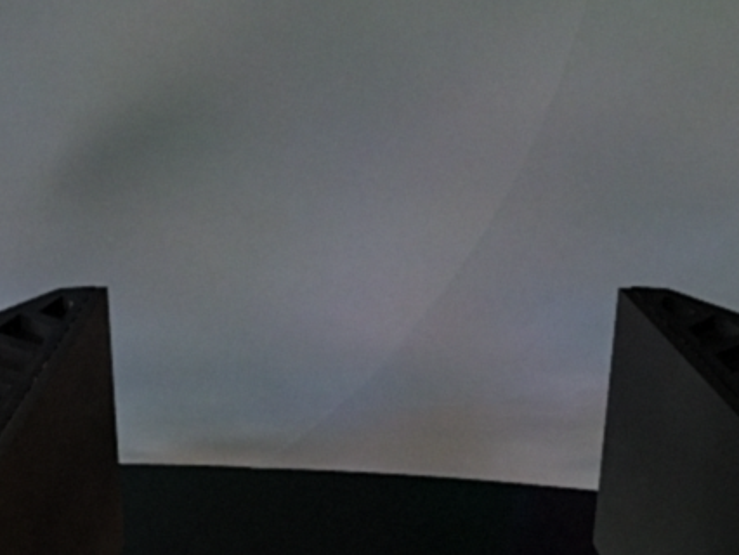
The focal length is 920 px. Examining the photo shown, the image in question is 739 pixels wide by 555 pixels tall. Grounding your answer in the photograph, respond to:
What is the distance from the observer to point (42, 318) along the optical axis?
76 millimetres

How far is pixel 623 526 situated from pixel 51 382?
0.05 metres

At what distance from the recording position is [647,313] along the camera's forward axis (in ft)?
0.26

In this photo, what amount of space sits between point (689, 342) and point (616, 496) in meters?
0.02

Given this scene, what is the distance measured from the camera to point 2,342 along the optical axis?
7.1 centimetres

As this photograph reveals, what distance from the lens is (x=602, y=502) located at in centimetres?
9.2

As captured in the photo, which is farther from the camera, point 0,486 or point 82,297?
point 82,297

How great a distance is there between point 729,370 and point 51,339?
5.2 cm

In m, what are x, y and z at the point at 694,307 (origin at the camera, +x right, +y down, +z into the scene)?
(0.028, 0.003, 0.082)

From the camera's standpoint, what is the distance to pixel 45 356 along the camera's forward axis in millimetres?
69

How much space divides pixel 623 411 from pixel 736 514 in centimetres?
2.1

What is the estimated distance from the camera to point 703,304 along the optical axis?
3.24 inches

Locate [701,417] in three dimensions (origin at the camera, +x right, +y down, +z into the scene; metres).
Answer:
(0.024, 0.010, 0.070)

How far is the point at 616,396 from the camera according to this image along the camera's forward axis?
3.43 inches

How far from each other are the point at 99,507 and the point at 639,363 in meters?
0.05

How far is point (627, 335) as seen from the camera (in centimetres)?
8.4

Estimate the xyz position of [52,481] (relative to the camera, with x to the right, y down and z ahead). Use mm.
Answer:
(-23, 15, 67)

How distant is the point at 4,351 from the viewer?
71mm
